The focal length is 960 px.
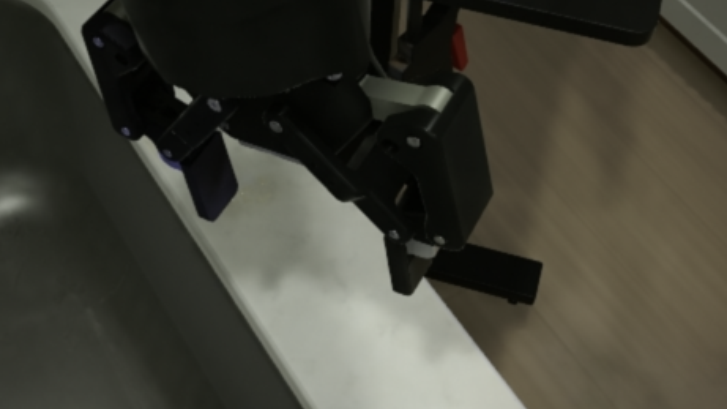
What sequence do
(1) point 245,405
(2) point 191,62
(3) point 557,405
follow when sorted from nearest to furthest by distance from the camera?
(2) point 191,62 < (1) point 245,405 < (3) point 557,405

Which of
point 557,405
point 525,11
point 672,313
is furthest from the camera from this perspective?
point 672,313

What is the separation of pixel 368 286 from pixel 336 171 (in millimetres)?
232

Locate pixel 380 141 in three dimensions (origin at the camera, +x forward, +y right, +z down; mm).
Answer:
(298, 5, -20)

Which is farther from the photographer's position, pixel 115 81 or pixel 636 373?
pixel 636 373

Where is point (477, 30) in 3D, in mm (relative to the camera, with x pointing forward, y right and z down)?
(1924, 227, -347)

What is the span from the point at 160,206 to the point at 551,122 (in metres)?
1.298

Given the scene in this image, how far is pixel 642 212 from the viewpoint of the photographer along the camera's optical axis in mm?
1705

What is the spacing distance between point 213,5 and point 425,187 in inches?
3.56

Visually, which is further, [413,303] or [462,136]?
[413,303]

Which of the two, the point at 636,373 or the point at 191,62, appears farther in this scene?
the point at 636,373

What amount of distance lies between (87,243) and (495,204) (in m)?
1.003

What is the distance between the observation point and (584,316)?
5.204 ft

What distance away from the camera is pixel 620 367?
5.052 feet

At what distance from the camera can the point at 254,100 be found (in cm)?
32.1

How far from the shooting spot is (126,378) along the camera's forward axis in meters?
0.756

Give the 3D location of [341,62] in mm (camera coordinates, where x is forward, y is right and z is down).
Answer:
(289, -7, -43)

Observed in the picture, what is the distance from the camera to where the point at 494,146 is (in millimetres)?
1769

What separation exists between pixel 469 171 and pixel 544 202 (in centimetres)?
142.4

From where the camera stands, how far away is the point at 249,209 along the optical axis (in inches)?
22.37

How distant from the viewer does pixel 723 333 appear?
1581mm

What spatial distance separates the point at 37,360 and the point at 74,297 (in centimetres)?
6.0

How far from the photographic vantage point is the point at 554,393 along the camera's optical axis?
150.9cm
